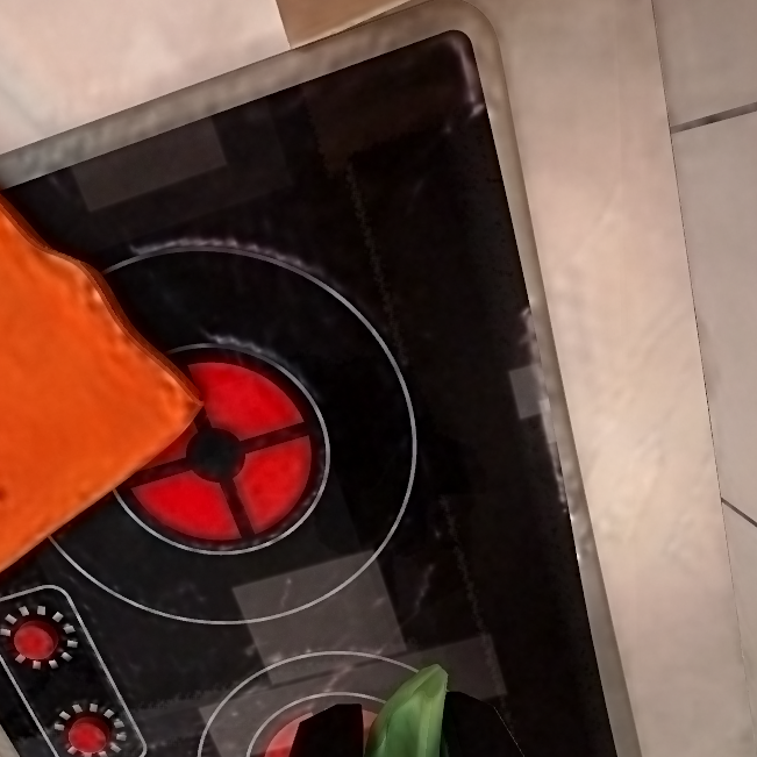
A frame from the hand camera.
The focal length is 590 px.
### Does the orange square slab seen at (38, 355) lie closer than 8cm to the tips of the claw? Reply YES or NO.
NO

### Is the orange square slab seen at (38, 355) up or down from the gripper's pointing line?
up

